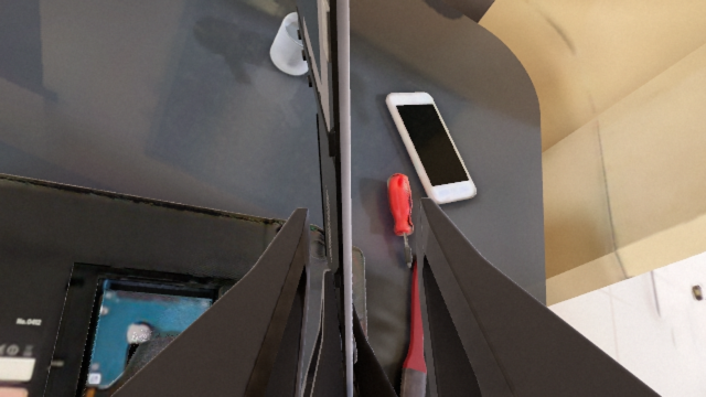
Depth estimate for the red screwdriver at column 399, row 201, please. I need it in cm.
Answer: 49.9
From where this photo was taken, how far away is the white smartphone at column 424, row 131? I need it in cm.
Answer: 58.1
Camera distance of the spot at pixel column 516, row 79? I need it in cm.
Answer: 75.2
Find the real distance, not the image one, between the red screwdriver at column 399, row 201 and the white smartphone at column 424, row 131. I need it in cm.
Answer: 12.1
